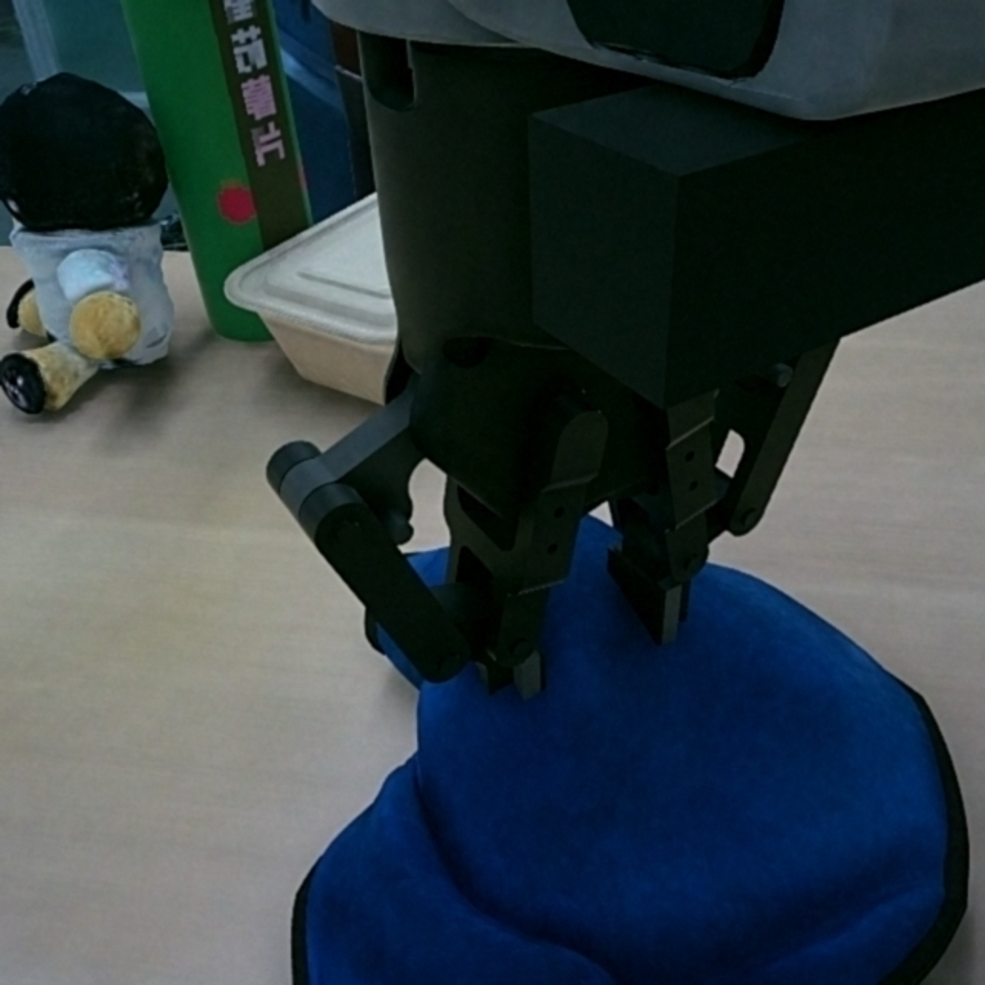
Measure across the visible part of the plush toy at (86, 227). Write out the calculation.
Actual size ≈ 14.1 cm
Opposite edges: (86, 78), (86, 380)
Size in the image = 380 - 78 = 302 px
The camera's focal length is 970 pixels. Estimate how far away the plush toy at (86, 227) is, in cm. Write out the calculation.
Distance from the camera = focal length × actual size / size in the image = 970 × 14.1 / 302 = 45.3 cm
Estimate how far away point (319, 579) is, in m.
0.383
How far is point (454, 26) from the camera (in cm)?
12.6
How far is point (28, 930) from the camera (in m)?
0.275
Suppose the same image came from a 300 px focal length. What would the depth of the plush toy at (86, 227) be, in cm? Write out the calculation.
Distance from the camera = focal length × actual size / size in the image = 300 × 14.1 / 302 = 14.0 cm
